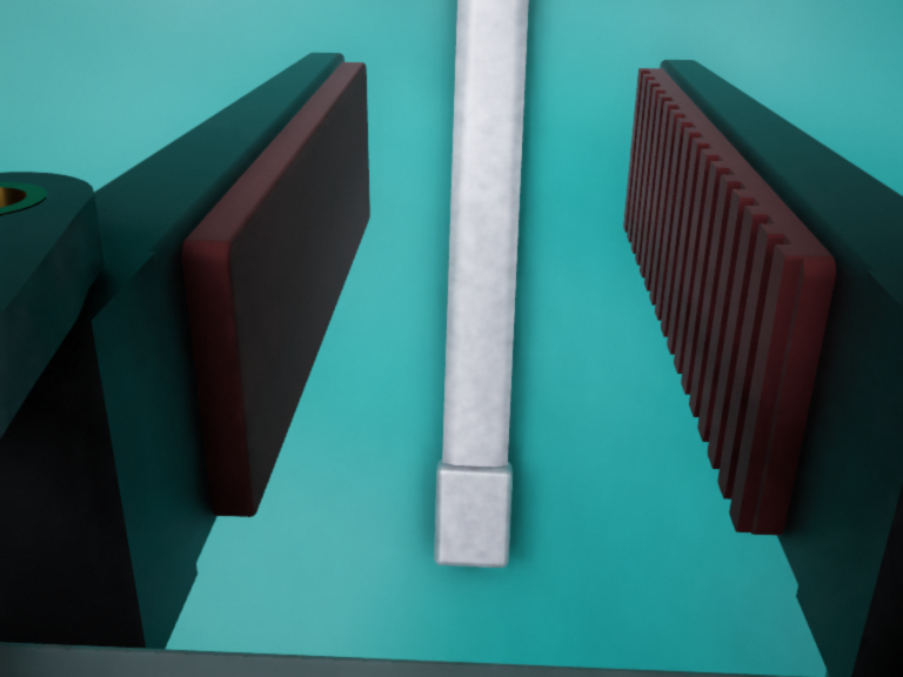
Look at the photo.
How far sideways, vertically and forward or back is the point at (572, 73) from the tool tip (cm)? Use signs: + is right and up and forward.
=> [+1.3, +0.1, +5.3]
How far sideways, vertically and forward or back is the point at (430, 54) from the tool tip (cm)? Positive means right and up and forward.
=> [-1.2, +0.4, +5.3]
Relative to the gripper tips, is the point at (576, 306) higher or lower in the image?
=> lower
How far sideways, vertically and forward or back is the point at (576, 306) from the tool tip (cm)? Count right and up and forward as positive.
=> [+1.6, -4.0, +4.1]
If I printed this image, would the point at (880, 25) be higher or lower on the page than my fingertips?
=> higher
